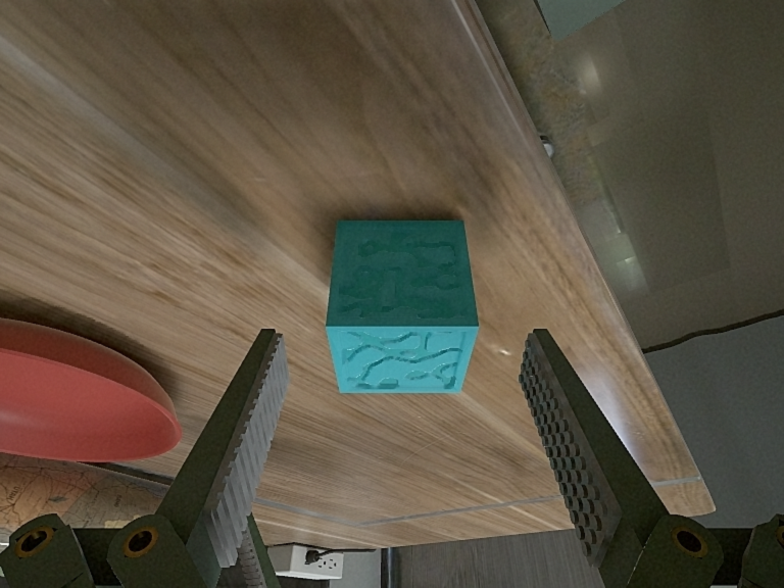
How wide do my fingers need to spread to hold the teal block at (x=390, y=347)? Spell it out.
Answer: Fifty millimetres
Say how far the white box at (x=293, y=557) is from the red plate at (x=47, y=417). Spell it out.
Answer: Six hundred fifteen millimetres
Estimate the distance between the camera and the red plate at (x=47, y=417). Spell it out.
Answer: Three hundred fourteen millimetres
